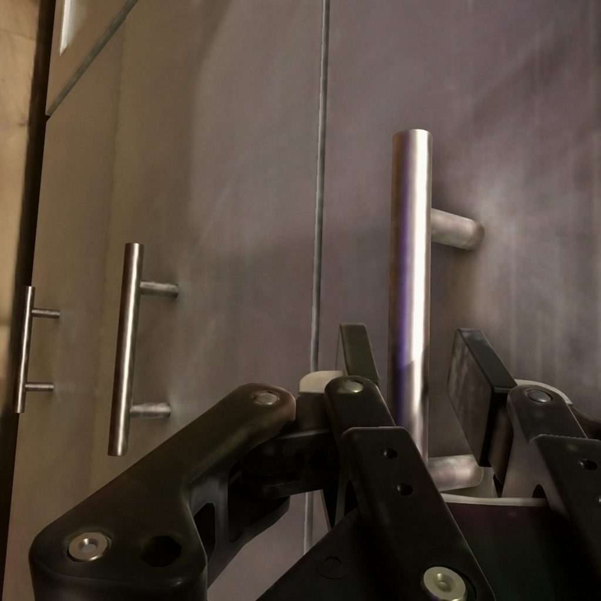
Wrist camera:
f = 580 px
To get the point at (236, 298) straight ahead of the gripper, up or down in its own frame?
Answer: down
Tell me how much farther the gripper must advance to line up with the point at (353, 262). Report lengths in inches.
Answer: 3.0 inches
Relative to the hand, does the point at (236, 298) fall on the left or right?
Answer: left
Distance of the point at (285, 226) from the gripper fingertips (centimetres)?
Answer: 12.8 centimetres
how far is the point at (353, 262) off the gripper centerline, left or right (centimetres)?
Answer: left: 1.1 centimetres
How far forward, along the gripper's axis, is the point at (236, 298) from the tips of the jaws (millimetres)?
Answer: 138 millimetres
